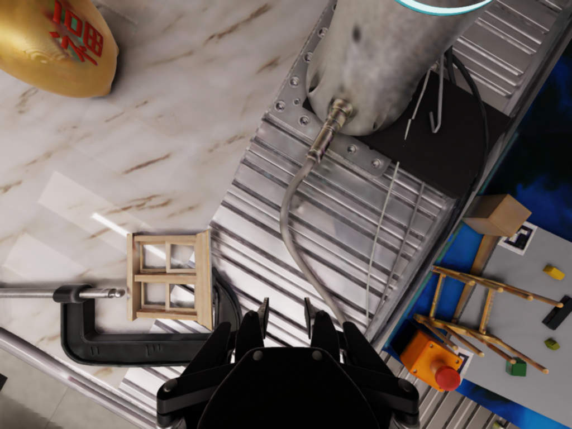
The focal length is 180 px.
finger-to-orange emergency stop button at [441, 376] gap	34.9 cm
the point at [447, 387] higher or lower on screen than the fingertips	lower
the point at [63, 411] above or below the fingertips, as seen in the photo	below
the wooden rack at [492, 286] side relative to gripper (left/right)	right
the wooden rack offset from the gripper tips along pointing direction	12.5 cm
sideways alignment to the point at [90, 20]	left: 26.3 cm
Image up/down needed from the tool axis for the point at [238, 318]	down
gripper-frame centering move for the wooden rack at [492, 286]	right: 37.1 cm and down: 3.1 cm
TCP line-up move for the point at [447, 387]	right: 28.2 cm and down: 20.4 cm
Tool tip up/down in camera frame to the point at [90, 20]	up
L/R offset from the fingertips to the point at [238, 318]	left: 7.8 cm
